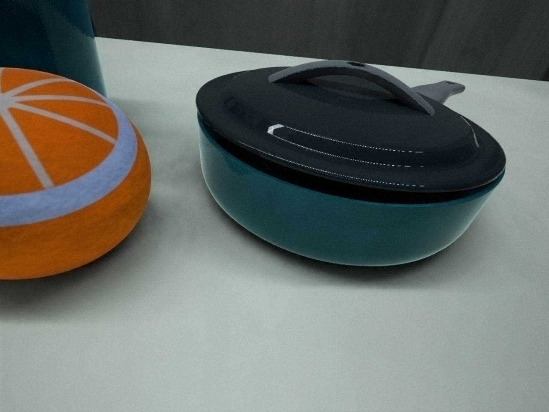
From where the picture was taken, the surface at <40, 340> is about 6.6 centimeters away.
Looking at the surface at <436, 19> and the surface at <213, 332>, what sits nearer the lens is the surface at <213, 332>.
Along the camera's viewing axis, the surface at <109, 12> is 41.6 centimeters out.
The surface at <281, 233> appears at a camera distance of 8.4 centimeters.
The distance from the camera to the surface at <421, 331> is 7.7 centimeters.
